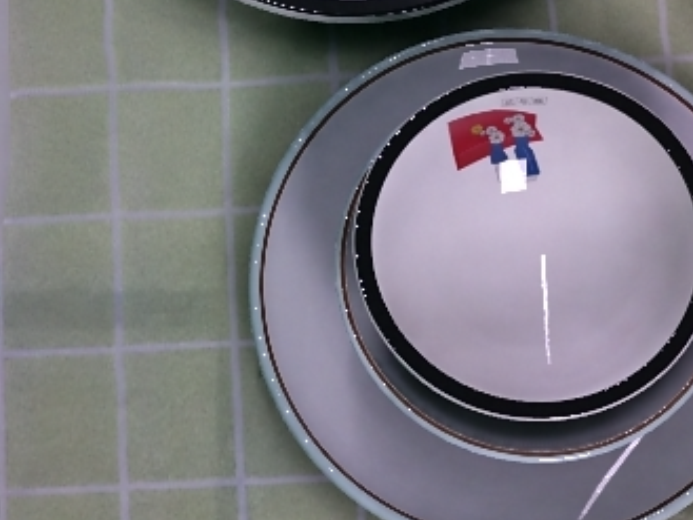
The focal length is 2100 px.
Give me the range from the camera to the white bowl @ (496, 302). Use a full sentence.

The white bowl @ (496, 302) appears at a camera distance of 69.6 cm.

Looking at this photo, what's the depth of point (274, 390)? Use a full sentence.

Point (274, 390) has a depth from the camera of 68.7 cm.

From the white bowl @ (496, 302), how far is point (274, 390)? Use a full sentence.

Point (274, 390) lies at a distance from the white bowl @ (496, 302) of about 7.9 cm.

What depth would a depth sensor at the camera report for point (401, 384)? Use a full sentence.

The range from the camera to point (401, 384) is 67.5 cm.

Please tell me the depth of point (325, 38) as seen from the camera. Use a full sentence.

From the lens, point (325, 38) is about 74.2 cm away.

What's the distance to point (211, 30) from the camera position? Use a full sentence.

In this image, the depth of point (211, 30) is roughly 74.3 cm.

Work out how far point (247, 133) is from point (401, 384). Use a full sentence.

The vector from point (247, 133) to point (401, 384) has a length of 11.5 cm.

